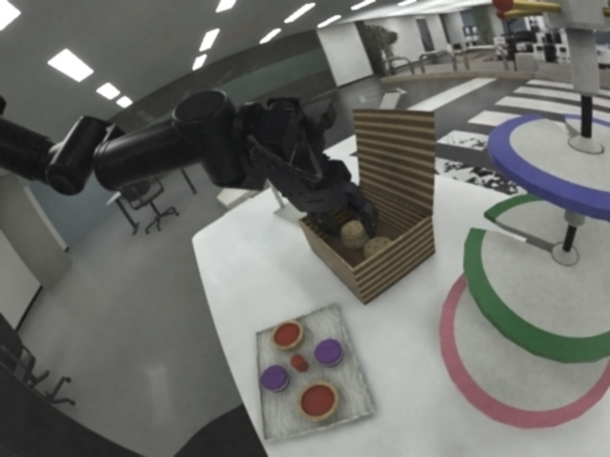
From the camera, the tart @ (x=320, y=394) is more distant than the stand @ (x=507, y=6) by 217 millimeters.
The depth gap between the point at (x=330, y=413) and the farther macaron @ (x=331, y=358) is 58 millimeters.
Relative to the camera, the point at (x=247, y=312) is deeper than the point at (x=338, y=265) by 66 millimeters.
In camera coordinates, the point at (x=84, y=124) has a depth of 310 millimeters.
Measured in 3D, the distance from the tart @ (x=320, y=394) to the macaron @ (x=331, y=358) is 49 millimeters.
The camera sees the point at (x=311, y=196) at a depth of 363 millimeters.
The depth of the point at (x=160, y=367) is 1372 millimeters.
